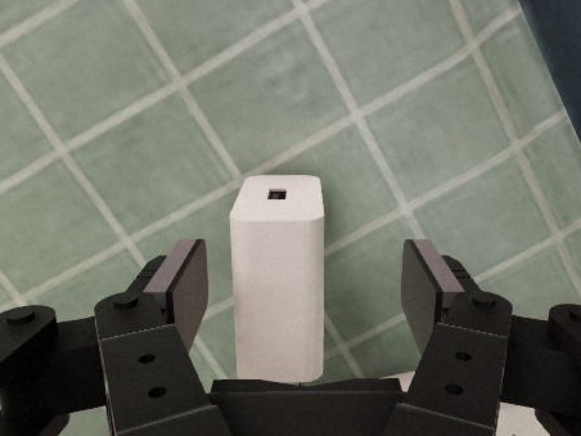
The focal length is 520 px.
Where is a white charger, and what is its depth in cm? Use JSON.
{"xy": [265, 347], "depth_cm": 14.6}
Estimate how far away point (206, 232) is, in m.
0.191
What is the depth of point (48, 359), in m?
0.099
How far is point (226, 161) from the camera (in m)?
0.184
